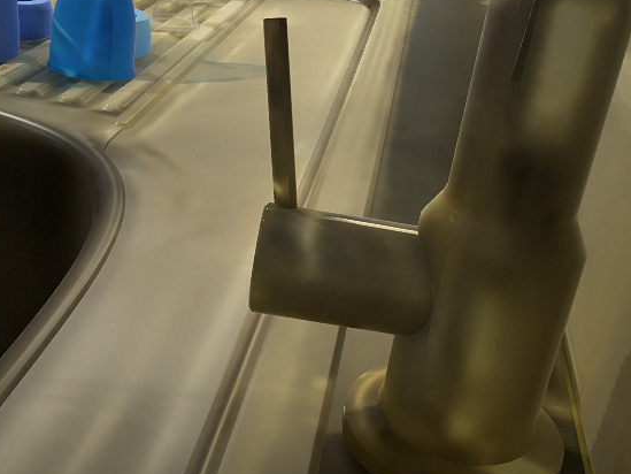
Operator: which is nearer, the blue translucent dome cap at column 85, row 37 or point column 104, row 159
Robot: Point column 104, row 159
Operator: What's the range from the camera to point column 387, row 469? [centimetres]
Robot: About 21.8 cm
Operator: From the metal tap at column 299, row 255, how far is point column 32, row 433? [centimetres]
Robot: About 8.4 cm
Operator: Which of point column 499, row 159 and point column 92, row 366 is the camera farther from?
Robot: Point column 92, row 366
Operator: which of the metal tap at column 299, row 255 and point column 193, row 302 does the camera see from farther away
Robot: Point column 193, row 302
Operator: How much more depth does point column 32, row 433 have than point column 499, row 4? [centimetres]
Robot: About 4.2 cm
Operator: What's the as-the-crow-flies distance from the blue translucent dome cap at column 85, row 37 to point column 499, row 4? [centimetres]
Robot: About 33.7 cm
